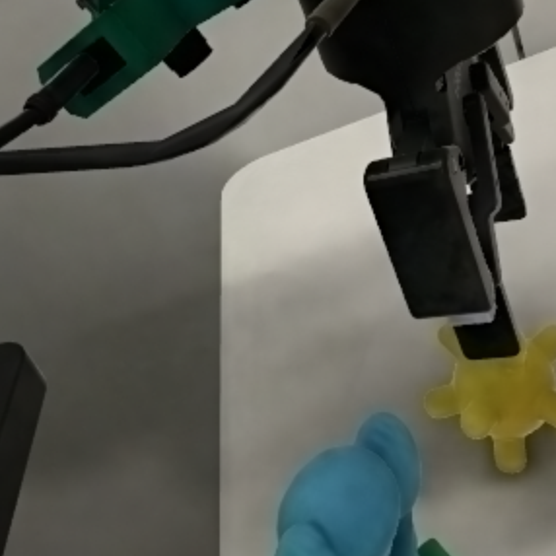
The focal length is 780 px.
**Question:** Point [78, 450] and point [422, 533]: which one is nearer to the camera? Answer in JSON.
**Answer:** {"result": "point [422, 533]"}

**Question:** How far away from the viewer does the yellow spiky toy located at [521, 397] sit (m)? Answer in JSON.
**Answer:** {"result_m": 0.362}

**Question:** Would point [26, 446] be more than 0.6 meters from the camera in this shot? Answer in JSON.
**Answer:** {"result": false}

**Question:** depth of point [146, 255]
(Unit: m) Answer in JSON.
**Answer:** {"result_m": 0.828}

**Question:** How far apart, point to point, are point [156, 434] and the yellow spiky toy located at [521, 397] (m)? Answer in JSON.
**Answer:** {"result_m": 0.672}

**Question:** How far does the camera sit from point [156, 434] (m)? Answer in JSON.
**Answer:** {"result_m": 0.971}

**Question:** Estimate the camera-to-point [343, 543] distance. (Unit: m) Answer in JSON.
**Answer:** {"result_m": 0.239}

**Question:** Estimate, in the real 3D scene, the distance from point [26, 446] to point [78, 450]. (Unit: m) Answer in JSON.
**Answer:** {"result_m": 0.603}

